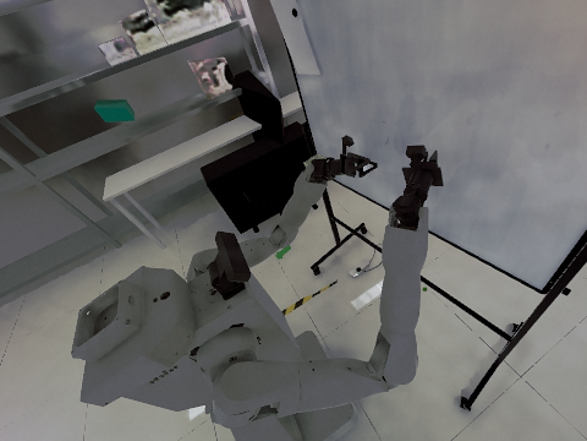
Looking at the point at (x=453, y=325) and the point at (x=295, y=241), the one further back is the point at (x=295, y=241).
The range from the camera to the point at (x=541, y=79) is 0.50 m.
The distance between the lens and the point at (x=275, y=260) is 2.38 m.
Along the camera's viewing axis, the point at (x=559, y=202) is 0.60 m out.
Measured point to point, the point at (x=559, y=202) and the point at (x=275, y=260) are 2.00 m apart.
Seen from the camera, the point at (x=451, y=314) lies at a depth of 1.59 m.
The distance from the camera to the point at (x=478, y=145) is 0.69 m.
